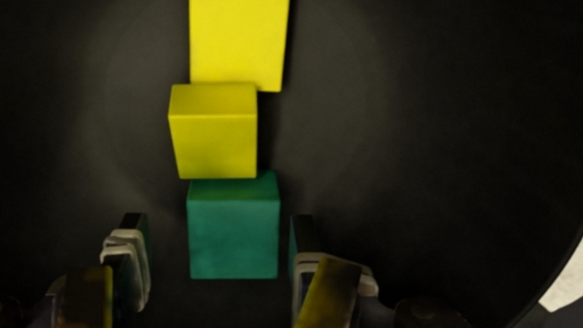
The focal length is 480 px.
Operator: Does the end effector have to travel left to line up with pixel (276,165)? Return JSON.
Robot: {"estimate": false}
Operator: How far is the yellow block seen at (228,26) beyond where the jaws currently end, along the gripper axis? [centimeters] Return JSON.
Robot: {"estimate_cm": 1.0}
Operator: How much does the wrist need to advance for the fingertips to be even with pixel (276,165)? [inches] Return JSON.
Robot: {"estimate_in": 1.0}
